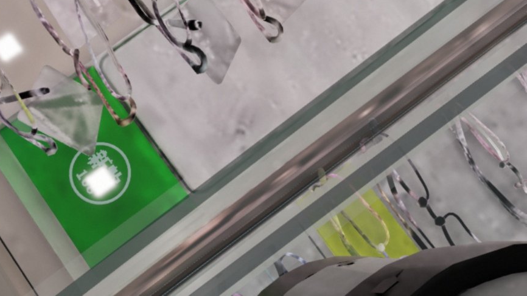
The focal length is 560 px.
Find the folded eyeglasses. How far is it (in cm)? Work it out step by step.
Position in the image: (69, 5)
Edge pixels: (55, 41), (113, 3)
Size in the image = √((113 - 55)² + (41 - 3)²) = 69 px
Real size ≈ 3.1 cm
Distance = focal length · real size / size in the image = 560 · 3.1 / 69 = 25.2 cm
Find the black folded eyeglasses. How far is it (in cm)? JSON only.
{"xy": [208, 33], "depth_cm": 25.4}
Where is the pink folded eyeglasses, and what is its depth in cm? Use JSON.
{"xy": [270, 2], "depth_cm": 25.7}
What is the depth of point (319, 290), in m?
0.102
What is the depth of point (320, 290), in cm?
10.2
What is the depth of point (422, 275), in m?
0.071
